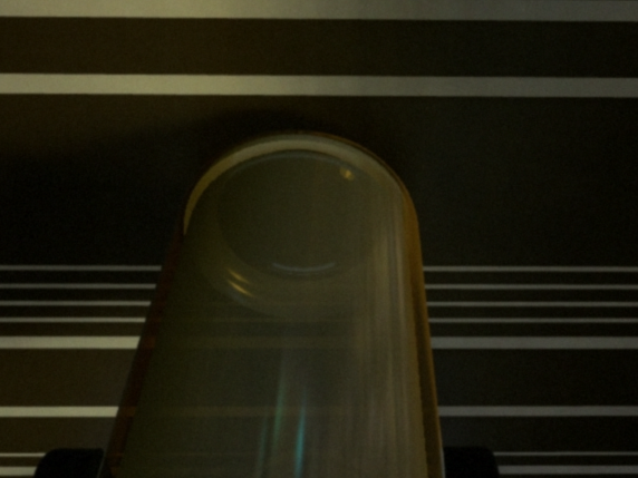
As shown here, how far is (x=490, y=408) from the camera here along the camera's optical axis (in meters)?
0.188

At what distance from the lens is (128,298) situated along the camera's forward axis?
6.60 inches

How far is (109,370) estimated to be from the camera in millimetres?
182

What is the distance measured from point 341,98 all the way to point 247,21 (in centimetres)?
2.1

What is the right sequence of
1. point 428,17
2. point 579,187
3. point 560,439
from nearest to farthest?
point 428,17 → point 579,187 → point 560,439

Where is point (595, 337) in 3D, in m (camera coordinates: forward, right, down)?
(0.172, 0.063, 0.022)

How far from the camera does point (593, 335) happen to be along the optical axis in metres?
0.171

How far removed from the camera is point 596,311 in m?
0.167

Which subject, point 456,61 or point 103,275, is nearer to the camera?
point 456,61

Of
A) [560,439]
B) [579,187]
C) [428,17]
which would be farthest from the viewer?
[560,439]

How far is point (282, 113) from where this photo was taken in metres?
0.138

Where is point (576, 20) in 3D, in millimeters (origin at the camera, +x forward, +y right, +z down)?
(126, 43, -37)

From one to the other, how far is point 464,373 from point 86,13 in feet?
0.372

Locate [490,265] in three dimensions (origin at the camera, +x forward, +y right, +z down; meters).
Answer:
(0.159, 0.036, 0.006)

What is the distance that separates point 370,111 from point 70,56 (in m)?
0.053

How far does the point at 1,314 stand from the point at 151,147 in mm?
58

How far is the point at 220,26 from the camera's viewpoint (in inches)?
5.06

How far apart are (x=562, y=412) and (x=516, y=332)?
0.105ft

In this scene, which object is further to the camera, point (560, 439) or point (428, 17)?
point (560, 439)

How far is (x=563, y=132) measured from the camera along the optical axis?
0.456 feet

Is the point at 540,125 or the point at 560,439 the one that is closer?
the point at 540,125

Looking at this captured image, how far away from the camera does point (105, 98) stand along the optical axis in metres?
0.138

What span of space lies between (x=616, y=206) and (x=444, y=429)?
0.247ft
